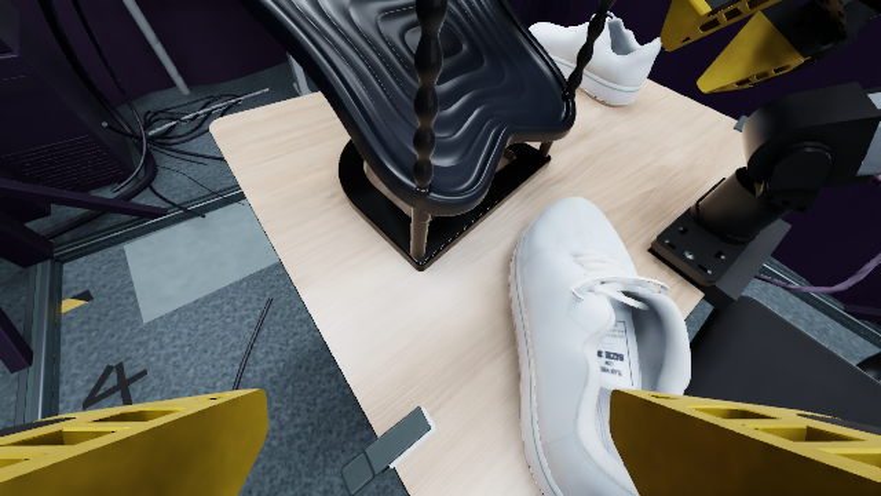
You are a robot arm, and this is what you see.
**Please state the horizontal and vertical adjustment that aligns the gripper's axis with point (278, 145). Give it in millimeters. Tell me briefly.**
Move the gripper 229mm left and 148mm up.

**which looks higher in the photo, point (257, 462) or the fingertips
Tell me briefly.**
In the photo, the fingertips appear higher than point (257, 462).

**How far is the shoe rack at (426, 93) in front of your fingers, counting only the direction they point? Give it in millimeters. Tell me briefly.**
Roughly 102mm.

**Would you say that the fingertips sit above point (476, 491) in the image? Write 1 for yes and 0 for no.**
1.

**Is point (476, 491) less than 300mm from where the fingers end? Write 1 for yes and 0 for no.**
1

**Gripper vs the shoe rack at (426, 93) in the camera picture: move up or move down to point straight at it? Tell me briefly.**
Needs to go up.

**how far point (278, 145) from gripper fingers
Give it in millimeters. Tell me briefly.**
Distance is 445mm.

